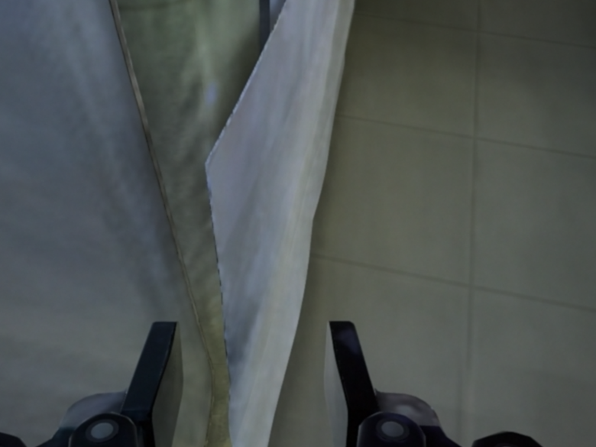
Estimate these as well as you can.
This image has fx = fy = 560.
Query: How close are the fingertips to the spot at pixel <311, 3>, distance-wise? Round it.
Result: 4 in
Query: The spot at pixel <523, 341> is on the left or the right of the end effector?
Result: right
Query: Robot self-check: advance 3 in in gripper direction; still short of the spot at pixel <523, 341>? Answer yes or no.
Result: yes
